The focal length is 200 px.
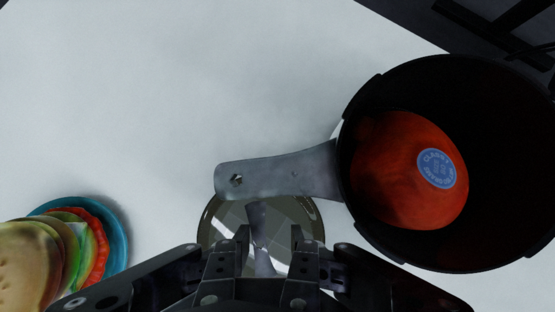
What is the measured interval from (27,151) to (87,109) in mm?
64

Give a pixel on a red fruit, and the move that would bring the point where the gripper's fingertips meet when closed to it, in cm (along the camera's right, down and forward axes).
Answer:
[427, 189], offset (8.3, -4.7, -5.6)

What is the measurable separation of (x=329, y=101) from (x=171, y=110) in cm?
15.4

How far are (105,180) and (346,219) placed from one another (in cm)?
22.2

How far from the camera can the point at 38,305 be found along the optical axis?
0.119m

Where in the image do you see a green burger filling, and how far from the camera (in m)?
[88,264], 0.151 m

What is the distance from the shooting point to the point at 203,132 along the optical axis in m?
0.192

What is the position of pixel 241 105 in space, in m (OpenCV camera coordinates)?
(-0.035, -0.049, 0.196)

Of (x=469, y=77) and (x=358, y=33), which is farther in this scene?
(x=358, y=33)

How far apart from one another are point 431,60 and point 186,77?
197 mm

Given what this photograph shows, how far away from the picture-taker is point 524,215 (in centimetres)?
11.1

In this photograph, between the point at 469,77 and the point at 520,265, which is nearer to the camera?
the point at 469,77

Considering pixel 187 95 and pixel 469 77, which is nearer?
pixel 469 77

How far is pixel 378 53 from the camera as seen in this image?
20.6 centimetres

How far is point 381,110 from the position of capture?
0.592 feet

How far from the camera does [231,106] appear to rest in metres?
0.196

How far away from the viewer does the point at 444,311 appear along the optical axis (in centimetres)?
6.2

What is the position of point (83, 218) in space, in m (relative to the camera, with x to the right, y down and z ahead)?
(-0.155, 0.050, 0.162)

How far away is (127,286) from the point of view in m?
0.074

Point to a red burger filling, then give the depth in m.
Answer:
(104, 252), 0.158 m
